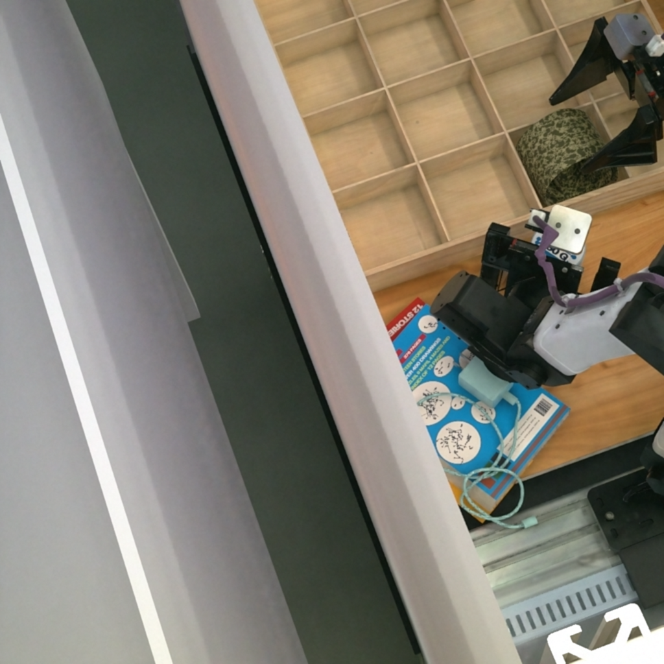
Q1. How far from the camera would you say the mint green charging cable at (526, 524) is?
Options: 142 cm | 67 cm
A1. 142 cm

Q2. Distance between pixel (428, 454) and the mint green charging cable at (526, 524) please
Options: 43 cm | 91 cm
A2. 91 cm

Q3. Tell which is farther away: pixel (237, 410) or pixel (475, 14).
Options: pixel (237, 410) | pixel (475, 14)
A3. pixel (237, 410)

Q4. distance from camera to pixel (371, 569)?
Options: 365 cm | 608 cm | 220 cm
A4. 220 cm

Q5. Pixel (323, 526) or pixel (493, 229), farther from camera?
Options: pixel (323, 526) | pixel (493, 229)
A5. pixel (323, 526)

